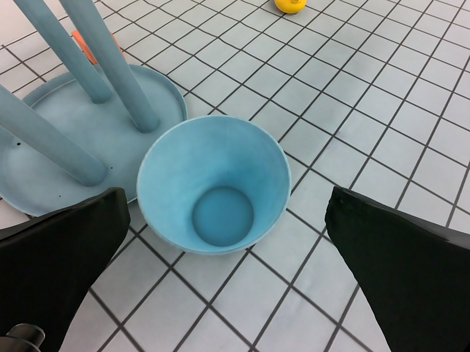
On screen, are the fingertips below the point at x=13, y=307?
no
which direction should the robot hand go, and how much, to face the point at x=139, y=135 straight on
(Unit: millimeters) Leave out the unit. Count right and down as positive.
-94, -8
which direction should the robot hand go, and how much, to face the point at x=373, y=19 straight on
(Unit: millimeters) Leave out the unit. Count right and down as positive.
+202, -142
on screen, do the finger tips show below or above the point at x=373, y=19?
below
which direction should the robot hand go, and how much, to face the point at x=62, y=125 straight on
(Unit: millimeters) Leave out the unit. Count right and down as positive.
-176, -17
